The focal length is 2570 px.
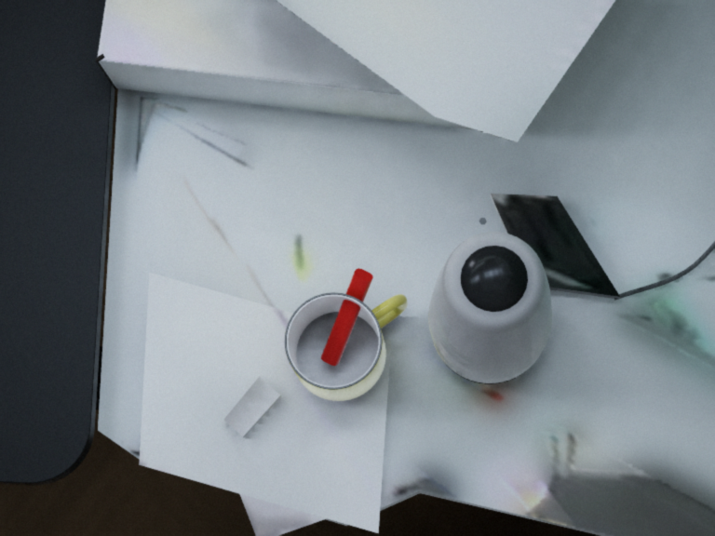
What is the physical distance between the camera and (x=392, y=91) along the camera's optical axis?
2158mm

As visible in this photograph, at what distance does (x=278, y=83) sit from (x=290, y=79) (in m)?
0.01

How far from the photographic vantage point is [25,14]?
7.456 feet

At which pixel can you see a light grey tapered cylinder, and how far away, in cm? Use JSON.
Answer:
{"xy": [510, 302], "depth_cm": 197.0}

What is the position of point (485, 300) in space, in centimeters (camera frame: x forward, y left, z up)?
(196.6, -9.8, -2.5)

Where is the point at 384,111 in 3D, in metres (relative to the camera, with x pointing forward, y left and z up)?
(2.229, -0.023, 0.136)

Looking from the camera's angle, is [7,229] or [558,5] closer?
[558,5]

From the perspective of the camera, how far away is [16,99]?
2261 mm

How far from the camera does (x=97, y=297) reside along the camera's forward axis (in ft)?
7.31

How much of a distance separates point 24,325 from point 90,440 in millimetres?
116

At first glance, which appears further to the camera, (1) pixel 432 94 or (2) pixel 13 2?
(2) pixel 13 2

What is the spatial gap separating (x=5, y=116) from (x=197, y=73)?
198 mm

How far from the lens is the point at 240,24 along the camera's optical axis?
217.3cm

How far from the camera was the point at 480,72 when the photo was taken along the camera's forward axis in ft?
6.60

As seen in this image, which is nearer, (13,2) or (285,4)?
(285,4)

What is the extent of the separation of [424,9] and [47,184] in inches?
16.39

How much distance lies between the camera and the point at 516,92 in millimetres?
2008

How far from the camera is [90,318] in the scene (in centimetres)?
222.6
